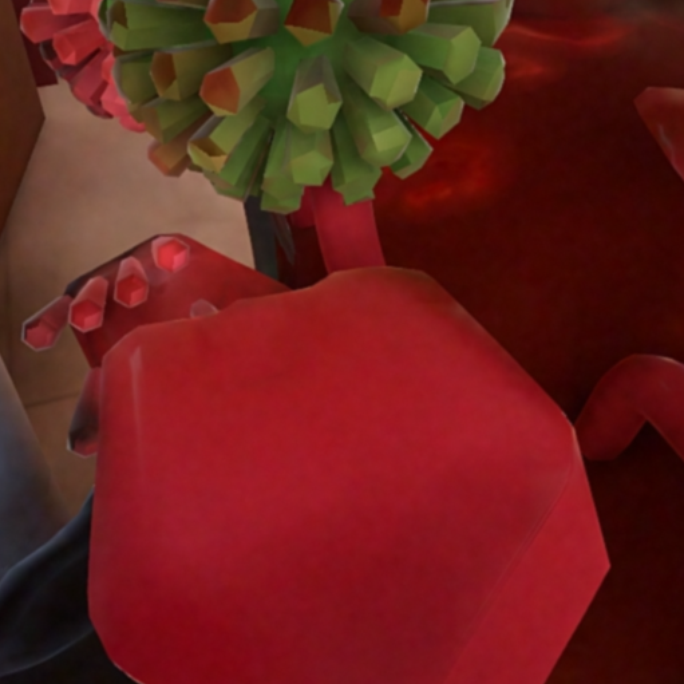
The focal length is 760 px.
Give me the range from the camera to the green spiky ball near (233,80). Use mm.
120 mm

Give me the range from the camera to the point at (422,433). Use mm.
96 mm

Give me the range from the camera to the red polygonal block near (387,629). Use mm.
81 mm

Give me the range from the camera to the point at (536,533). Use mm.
87 mm

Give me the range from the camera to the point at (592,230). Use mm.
219 mm

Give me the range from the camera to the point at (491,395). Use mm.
98 mm

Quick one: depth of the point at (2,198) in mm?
819 mm

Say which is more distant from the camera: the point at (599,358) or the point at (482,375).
the point at (599,358)

